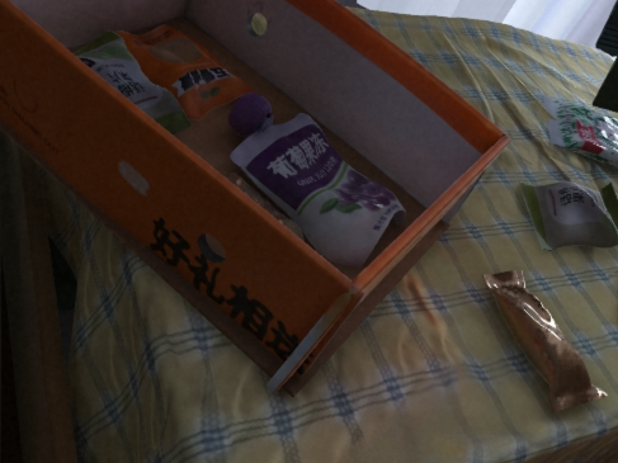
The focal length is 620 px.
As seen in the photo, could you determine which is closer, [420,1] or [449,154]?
[449,154]

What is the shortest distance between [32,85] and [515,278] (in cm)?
28.8

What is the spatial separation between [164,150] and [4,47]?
0.103 meters

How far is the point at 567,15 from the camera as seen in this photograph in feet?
3.851

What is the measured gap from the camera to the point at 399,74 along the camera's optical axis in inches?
15.24

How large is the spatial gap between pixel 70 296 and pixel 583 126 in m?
0.723

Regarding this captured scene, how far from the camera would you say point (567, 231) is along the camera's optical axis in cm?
43.5

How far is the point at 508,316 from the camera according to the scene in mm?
359

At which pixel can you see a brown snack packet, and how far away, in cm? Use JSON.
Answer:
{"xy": [543, 335], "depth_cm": 34.2}

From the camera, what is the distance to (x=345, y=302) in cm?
24.1

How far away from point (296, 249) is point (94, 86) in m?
0.113

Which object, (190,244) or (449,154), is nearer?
(190,244)

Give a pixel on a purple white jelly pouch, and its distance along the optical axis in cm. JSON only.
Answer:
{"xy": [309, 187], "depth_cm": 35.1}

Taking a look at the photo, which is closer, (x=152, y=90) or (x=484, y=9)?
(x=152, y=90)

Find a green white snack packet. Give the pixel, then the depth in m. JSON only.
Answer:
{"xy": [571, 222], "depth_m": 0.439}

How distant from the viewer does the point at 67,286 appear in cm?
89.1

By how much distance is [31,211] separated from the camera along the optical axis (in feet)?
1.283

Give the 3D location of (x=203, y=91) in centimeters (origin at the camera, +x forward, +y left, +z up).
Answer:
(39.6, 6.7, 8.9)

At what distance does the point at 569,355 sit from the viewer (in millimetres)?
339

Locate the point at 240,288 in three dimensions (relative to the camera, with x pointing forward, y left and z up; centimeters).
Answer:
(27.9, 3.1, -2.6)
